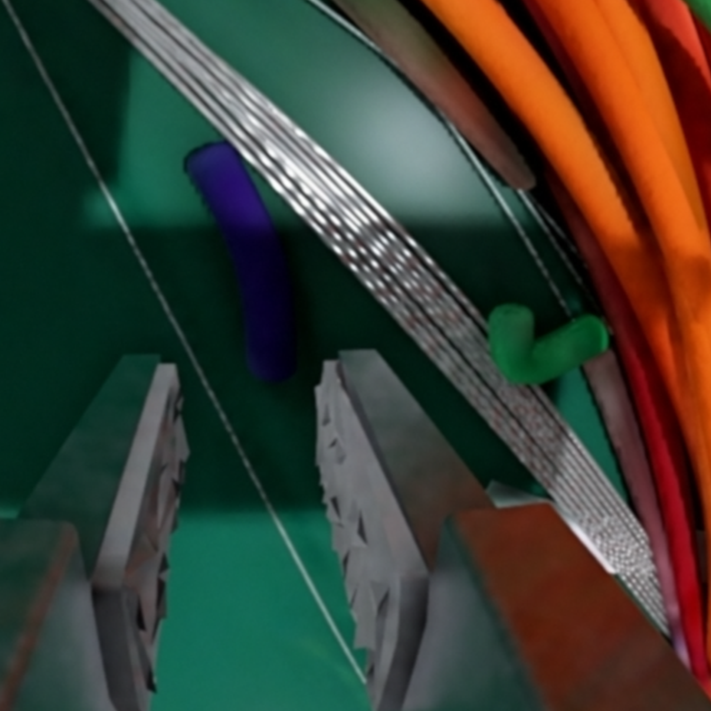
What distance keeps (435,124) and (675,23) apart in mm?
35

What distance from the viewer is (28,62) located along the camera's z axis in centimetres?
6.5

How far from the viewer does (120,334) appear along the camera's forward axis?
0.081 meters

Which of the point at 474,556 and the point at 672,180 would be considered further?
the point at 672,180

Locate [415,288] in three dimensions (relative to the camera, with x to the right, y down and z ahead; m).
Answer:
(0.008, -0.009, 0.084)

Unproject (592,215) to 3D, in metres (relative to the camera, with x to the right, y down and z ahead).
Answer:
(0.030, -0.017, 0.073)

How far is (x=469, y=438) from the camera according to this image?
0.097 m

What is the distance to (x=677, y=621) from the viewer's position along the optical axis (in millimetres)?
120

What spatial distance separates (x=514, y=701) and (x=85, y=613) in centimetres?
2.4

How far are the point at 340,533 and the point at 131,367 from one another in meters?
0.029

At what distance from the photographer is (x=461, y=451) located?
9.8 centimetres

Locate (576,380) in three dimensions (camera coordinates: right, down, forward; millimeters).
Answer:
(36, 4, 97)

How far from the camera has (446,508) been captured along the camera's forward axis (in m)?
0.044

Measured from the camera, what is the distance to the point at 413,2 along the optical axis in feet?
0.237

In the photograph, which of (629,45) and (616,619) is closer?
(616,619)

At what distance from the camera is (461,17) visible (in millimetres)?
62

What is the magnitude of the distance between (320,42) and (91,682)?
0.242ft

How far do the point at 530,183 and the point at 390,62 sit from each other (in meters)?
0.024

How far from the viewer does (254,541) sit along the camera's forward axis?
3.82 inches
